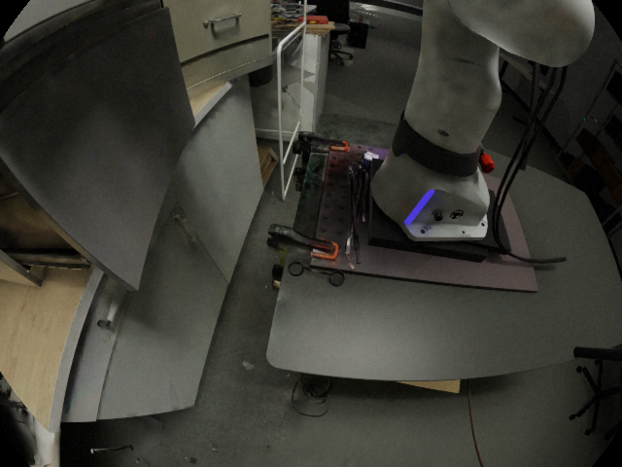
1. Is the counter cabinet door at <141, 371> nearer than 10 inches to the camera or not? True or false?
False.
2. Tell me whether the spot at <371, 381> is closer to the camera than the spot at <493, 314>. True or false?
False.
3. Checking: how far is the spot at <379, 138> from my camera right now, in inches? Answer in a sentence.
The image puts the spot at <379, 138> at a depth of 22.1 inches.
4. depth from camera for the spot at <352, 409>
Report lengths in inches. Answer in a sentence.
From the viewpoint of this photo, the spot at <352, 409> is 37.0 inches away.
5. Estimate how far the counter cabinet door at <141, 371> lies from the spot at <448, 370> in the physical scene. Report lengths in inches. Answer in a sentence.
The segment joining the spot at <448, 370> and the counter cabinet door at <141, 371> has a length of 27.8 inches.
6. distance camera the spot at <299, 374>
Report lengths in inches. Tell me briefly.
The depth of the spot at <299, 374> is 40.4 inches.
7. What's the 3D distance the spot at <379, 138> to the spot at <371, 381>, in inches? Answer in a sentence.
distance from the spot at <379, 138> to the spot at <371, 381> is roughly 40.6 inches
